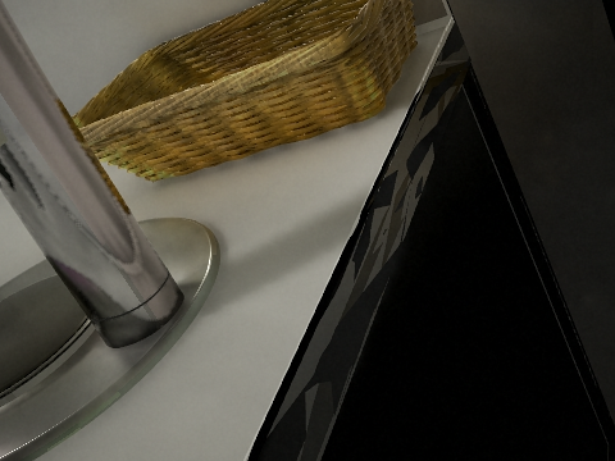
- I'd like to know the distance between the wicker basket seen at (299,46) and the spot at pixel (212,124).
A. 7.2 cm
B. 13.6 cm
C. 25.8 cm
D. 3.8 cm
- B.
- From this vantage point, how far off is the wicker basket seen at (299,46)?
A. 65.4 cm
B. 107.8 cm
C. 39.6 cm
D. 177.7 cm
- A.
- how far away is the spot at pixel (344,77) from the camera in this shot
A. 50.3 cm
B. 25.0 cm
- A.
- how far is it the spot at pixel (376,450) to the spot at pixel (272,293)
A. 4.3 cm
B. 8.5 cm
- B.
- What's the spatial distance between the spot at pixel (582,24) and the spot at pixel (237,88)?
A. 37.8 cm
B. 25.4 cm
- B.
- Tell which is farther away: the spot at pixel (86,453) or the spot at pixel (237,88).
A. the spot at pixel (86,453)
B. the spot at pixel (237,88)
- B.
